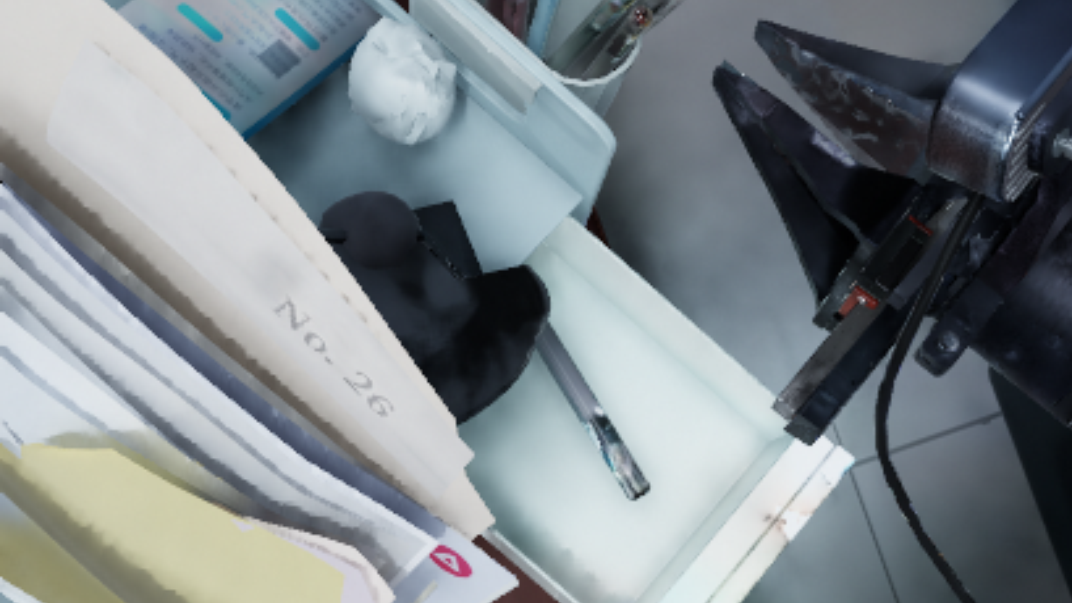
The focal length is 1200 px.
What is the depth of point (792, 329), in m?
1.414
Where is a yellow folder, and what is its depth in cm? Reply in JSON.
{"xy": [294, 596], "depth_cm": 25.8}
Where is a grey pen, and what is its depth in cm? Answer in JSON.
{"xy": [591, 405], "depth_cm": 48.6}
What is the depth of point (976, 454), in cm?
143.1
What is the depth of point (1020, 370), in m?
0.356
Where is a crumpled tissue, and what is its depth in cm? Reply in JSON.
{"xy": [389, 58], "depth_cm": 39.9}
